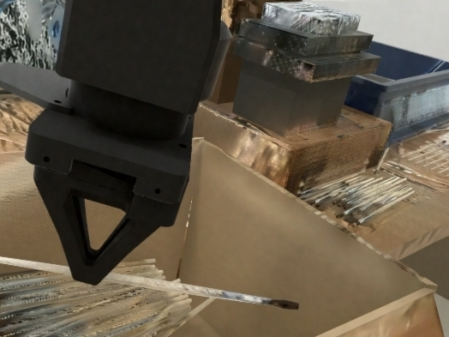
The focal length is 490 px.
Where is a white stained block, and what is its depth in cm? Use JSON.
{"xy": [300, 15], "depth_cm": 60.7}
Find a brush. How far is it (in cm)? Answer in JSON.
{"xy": [108, 296], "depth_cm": 35.6}
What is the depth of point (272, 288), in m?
0.355
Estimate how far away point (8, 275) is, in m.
0.344
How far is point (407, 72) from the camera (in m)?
1.127
